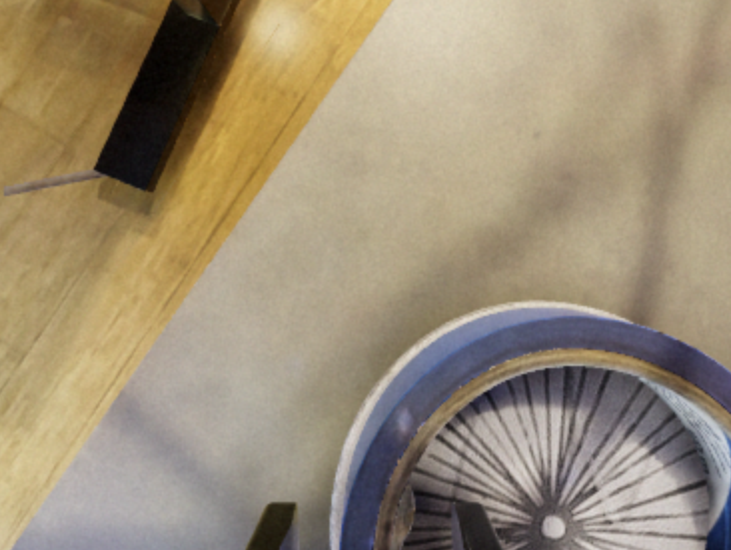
(1) Check whether the distance from the camera to pixel (458, 255) exceeds 36 centimetres.
Solution: No.
(2) Check whether the distance from the camera to pixel (164, 457) exceeds 10 centimetres.
Solution: Yes.
(3) Check whether the distance from the camera to pixel (192, 235) exceeds 51 centimetres.
Solution: Yes.
(4) Check whether the distance from the camera to pixel (404, 169) exceeds 34 centimetres.
Solution: No.
(5) Check whether the distance from the camera to pixel (576, 463) exceeds 30 centimetres.
Solution: No.
